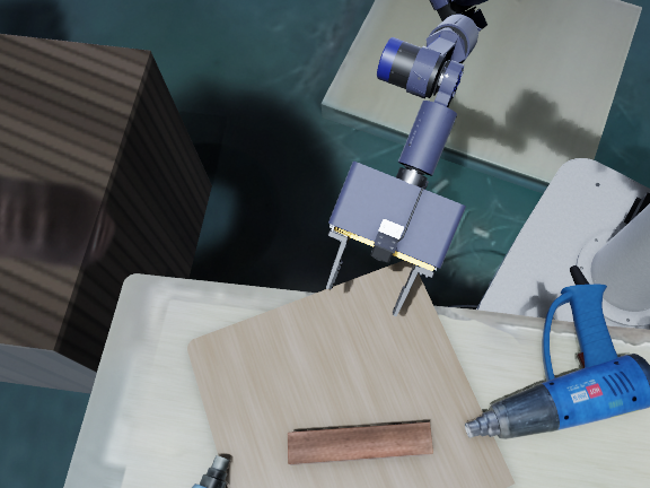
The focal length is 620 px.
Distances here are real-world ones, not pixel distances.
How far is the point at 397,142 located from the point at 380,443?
135.4 centimetres

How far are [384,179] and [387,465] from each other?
38.5 centimetres

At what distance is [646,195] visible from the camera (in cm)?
151.9

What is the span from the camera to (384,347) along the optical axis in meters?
0.89

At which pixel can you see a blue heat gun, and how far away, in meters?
[546,412], 0.801 meters

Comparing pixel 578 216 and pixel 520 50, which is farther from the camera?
pixel 520 50

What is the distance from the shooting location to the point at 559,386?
815mm

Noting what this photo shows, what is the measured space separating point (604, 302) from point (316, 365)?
0.89 metres

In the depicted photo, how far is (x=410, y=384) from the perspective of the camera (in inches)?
34.21

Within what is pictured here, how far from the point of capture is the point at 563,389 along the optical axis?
31.92 inches

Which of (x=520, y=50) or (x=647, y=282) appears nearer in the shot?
(x=647, y=282)

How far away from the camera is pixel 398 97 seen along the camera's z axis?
6.553ft

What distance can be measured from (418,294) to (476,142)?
3.704 ft

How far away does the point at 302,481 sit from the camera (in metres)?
0.83

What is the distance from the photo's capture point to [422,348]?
0.89 meters

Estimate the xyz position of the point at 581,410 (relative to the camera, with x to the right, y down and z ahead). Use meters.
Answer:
(0.338, 0.220, 0.800)

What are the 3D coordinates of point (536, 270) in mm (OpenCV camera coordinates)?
(521, 65, 1500)

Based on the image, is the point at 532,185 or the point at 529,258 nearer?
the point at 529,258
